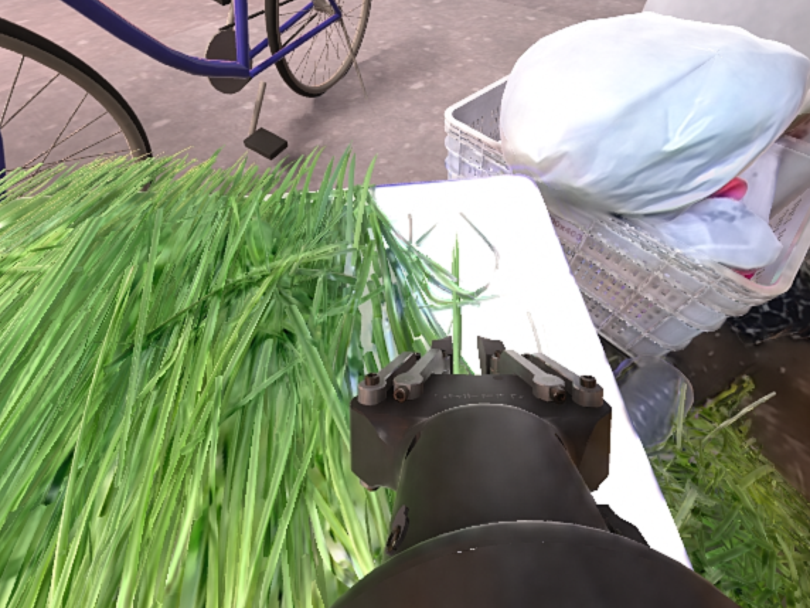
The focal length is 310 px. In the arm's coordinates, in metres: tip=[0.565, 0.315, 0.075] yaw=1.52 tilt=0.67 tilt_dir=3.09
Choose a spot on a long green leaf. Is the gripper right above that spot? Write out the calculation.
Long green leaf: pixel (388, 301)
Where the gripper would land: (461, 361)
Gap right in the picture ~ -0.067 m
Gap up in the picture ~ 0.052 m
Picture right, in the arm's axes = (cos(yaw), sin(yaw)) = (cos(1.52), sin(1.52)) = (0.051, 0.999)
Picture up, in the arm's axes = (-sin(yaw), cos(yaw)) = (-0.999, 0.051)
Move = gap right * picture right + gap up * picture up = -0.067 * (0.051, 0.999) + 0.052 * (-0.999, 0.051) = (-0.055, -0.064) m
Target = tip + move = (0.565, 0.315) + (-0.055, -0.064) = (0.510, 0.251) m
Length of the move = sqrt((-0.055)**2 + (-0.064)**2) = 0.084 m
Lined up (within 0.02 m)? 0.084 >= 0.02, so no
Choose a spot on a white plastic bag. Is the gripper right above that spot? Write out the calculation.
White plastic bag: pixel (705, 167)
Where the gripper would land: (461, 361)
Gap right in the picture ~ 0.266 m
Gap up in the picture ~ 0.202 m
Picture right, in the arm's axes = (cos(yaw), sin(yaw)) = (cos(1.52), sin(1.52)) = (0.051, 0.999)
Picture up, in the arm's axes = (-sin(yaw), cos(yaw)) = (-0.999, 0.051)
Move = gap right * picture right + gap up * picture up = 0.266 * (0.051, 0.999) + 0.202 * (-0.999, 0.051) = (-0.188, 0.276) m
Target = tip + move = (0.565, 0.315) + (-0.188, 0.276) = (0.377, 0.591) m
Length of the move = sqrt((-0.188)**2 + 0.276**2) = 0.334 m
Lined up (within 0.02 m)? 0.334 >= 0.02, so no
